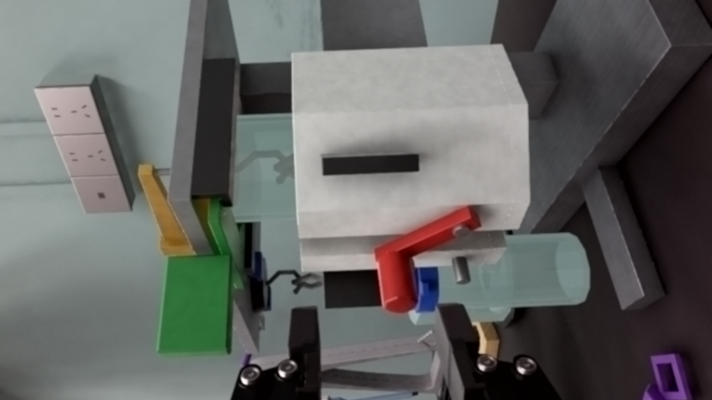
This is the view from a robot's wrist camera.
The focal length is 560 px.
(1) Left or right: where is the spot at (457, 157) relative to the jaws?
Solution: right
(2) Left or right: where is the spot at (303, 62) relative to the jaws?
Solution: left
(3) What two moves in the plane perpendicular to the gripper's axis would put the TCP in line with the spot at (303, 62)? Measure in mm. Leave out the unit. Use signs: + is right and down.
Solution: (-24, -68)
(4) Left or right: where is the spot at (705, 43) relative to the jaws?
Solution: right
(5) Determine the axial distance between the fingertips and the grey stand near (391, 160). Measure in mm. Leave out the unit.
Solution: 14
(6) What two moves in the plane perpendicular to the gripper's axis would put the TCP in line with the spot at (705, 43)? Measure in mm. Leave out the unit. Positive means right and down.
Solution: (143, -71)
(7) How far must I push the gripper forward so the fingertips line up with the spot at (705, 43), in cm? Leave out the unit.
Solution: 8.9
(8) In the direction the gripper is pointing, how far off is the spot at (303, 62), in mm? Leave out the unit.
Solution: 69
